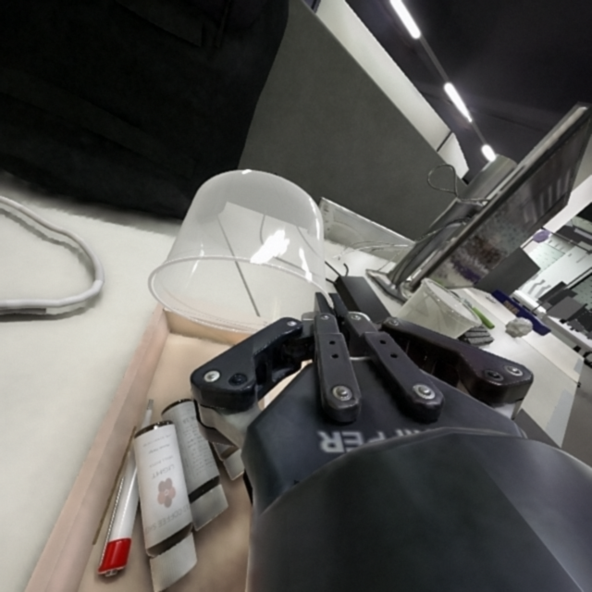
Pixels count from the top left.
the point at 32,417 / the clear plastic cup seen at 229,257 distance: 17.9 cm
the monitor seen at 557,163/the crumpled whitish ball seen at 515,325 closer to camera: the monitor
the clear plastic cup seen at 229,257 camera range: 10.6 cm
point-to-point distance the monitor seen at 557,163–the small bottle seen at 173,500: 69.0 cm
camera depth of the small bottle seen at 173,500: 13.7 cm
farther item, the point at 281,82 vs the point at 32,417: the point at 281,82
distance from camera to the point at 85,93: 27.8 cm
